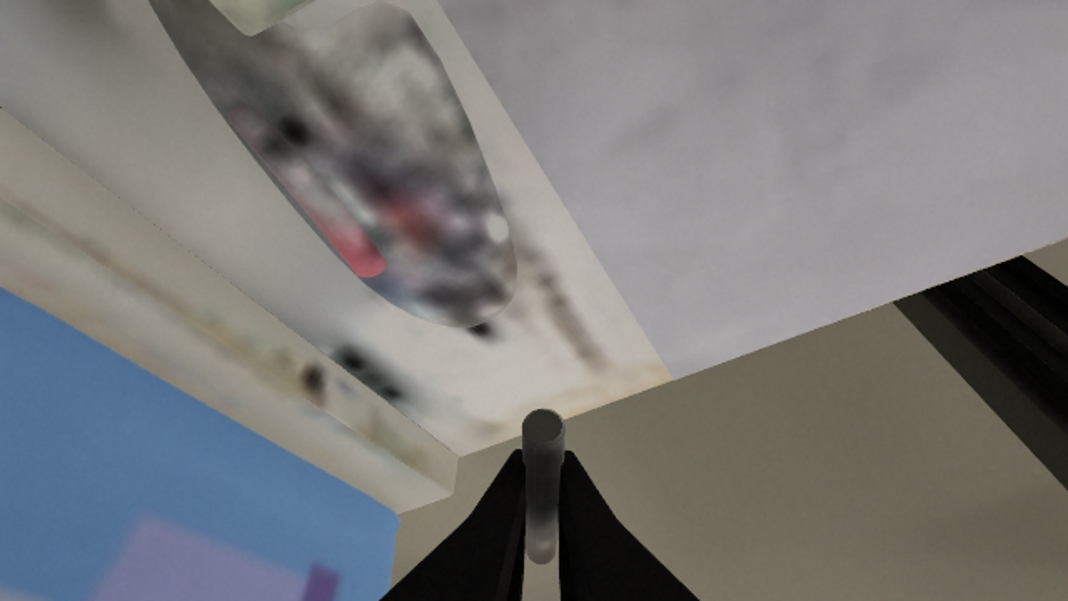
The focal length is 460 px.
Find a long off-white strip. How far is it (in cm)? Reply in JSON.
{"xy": [97, 289], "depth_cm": 11.7}
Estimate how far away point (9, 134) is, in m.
0.10
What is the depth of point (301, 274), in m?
0.14
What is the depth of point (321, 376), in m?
0.15
